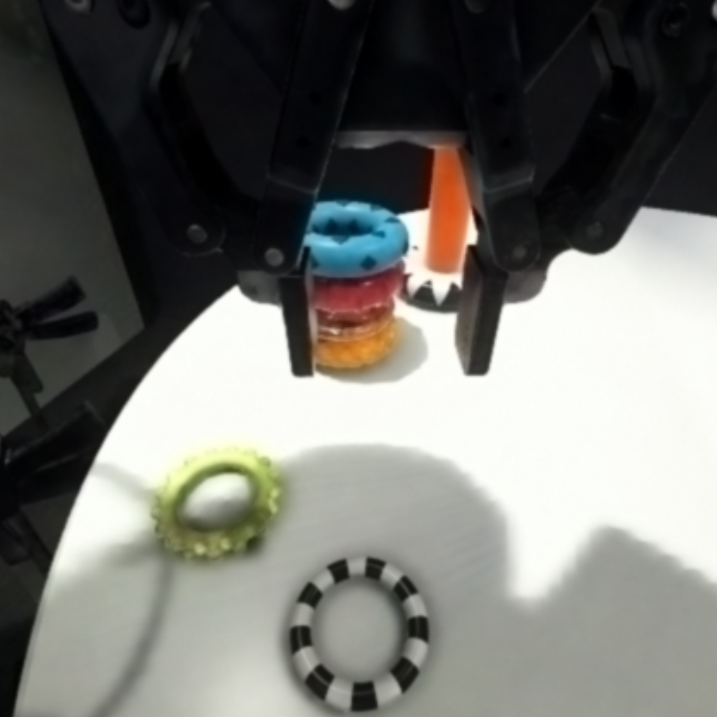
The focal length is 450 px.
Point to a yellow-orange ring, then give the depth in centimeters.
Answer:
(343,352), 33.4 centimeters

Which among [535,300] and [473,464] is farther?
[535,300]

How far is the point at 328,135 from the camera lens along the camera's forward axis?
0.09 m

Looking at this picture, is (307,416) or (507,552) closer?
(507,552)

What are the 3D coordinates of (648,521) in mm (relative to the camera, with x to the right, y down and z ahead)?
(161, 88, 245)

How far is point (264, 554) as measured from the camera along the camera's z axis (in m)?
0.23

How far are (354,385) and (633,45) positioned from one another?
10.43 inches

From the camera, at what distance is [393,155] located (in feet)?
4.79

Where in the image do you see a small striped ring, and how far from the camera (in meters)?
[371, 692], 0.179 meters

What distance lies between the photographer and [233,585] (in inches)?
8.71

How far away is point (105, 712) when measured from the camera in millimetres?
184

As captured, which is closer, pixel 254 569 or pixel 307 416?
pixel 254 569

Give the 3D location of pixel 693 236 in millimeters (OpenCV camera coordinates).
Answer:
(437, -159, 560)

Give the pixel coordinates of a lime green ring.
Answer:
[169,502]

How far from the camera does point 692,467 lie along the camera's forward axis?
0.27m

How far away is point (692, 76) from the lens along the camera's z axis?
89mm

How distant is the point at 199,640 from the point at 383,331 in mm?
222

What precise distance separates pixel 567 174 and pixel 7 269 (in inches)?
77.52

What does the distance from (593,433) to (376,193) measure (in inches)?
55.63

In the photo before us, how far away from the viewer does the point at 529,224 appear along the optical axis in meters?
0.11
